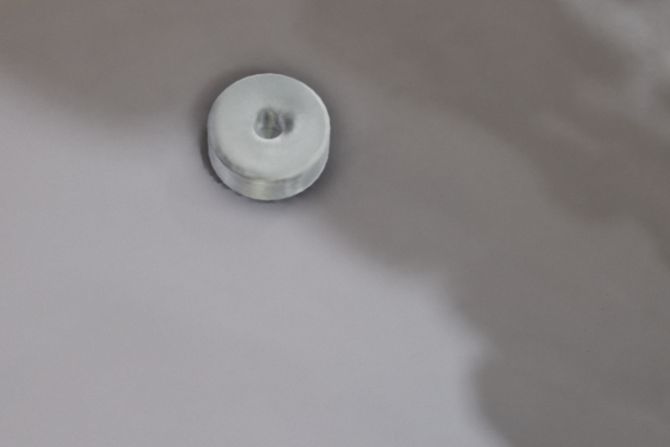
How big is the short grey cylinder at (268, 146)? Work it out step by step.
Physical span ≈ 2.6 cm
Edges: (268, 73), (268, 199)
Span in pixels = 199 - 73 = 126 px
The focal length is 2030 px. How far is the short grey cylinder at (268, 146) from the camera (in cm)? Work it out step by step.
Distance = focal length * physical span / span in pixels = 2030 * 2.6 / 126 = 41.9 cm
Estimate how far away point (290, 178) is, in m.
0.40
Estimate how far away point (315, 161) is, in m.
0.40
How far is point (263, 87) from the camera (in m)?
0.41
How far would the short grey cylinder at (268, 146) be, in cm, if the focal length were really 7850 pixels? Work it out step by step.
Distance = focal length * physical span / span in pixels = 7850 * 2.6 / 126 = 162.0 cm
